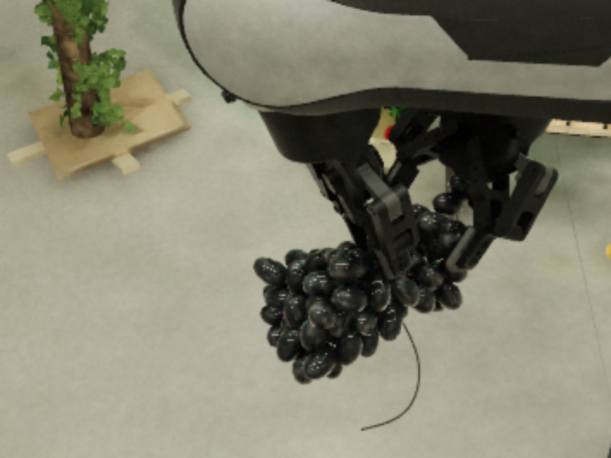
- How much more distant from the viewpoint is the spot at (596, 224) than the spot at (453, 14), in m?
= 1.59
- What's the distance from my viewpoint to the spot at (587, 43), in m?
= 0.26
- Kindly provide the distance between the spot at (453, 14) and the spot at (145, 321). [m]
= 1.60
- Which object, the spot at (425, 159) or the spot at (67, 150), has more distance to the camera?
= spot at (67, 150)
- What is the depth separation between the spot at (493, 446) and the spot at (145, 321), the farther of the two, in m?
= 0.31
- Determine the distance from the spot at (425, 159) to the spot at (596, 224). [m]
= 1.36
- Measure the spot at (493, 446) to the spot at (67, 150), straight line. [m]
= 1.44
